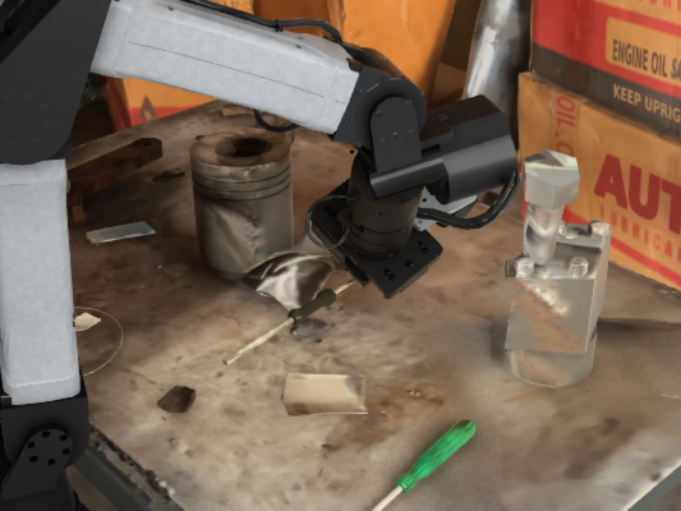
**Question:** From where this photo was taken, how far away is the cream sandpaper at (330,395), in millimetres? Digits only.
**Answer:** 1048

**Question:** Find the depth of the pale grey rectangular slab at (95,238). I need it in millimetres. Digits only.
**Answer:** 1308

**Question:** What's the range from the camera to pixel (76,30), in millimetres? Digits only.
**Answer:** 643

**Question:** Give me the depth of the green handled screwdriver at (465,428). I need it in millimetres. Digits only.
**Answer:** 981

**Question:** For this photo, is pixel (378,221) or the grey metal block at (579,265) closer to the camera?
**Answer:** pixel (378,221)

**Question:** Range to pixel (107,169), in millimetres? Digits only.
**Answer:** 1393

